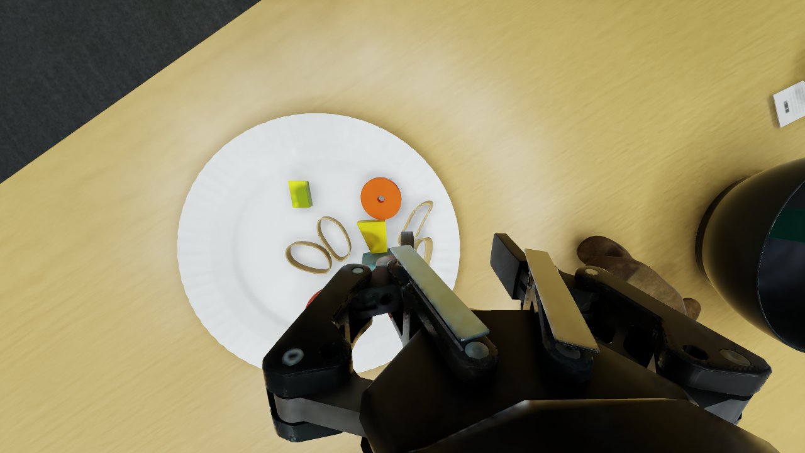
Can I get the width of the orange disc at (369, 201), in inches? 1.3in
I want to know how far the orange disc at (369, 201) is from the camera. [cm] 23.8cm
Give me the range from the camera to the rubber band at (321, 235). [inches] 9.6in
